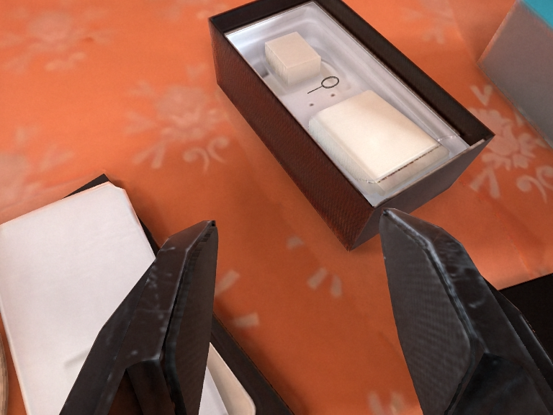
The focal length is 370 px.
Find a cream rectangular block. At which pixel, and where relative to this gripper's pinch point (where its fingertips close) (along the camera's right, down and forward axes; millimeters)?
[369,122], offset (55, -60, 135)

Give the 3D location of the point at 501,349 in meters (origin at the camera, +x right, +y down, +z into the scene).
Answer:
(0.033, 0.021, 0.054)

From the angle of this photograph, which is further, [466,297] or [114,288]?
[114,288]

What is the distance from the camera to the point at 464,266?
67 millimetres

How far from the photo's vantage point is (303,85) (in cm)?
27.6

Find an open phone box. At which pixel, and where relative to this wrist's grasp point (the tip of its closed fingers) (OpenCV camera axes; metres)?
(273, 130), offset (-0.008, -0.058, 0.149)

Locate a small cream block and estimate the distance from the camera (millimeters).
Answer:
(294, 50), 269 millimeters

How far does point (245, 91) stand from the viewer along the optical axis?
10.42 inches

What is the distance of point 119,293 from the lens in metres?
0.207

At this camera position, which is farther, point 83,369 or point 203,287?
point 203,287

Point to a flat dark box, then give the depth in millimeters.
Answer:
(262,387), 197 millimeters

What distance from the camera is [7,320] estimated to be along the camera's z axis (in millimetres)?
198

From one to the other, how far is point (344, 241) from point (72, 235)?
6.67 inches

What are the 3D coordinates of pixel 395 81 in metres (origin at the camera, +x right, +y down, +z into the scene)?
(0.084, -0.089, 0.259)

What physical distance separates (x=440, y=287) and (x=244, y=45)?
0.857ft

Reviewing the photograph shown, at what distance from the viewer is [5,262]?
0.705 feet

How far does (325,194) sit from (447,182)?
0.286 feet

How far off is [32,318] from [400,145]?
234 mm

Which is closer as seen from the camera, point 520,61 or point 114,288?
point 114,288

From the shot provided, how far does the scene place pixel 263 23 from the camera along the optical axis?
284 mm

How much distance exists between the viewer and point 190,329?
6.7cm
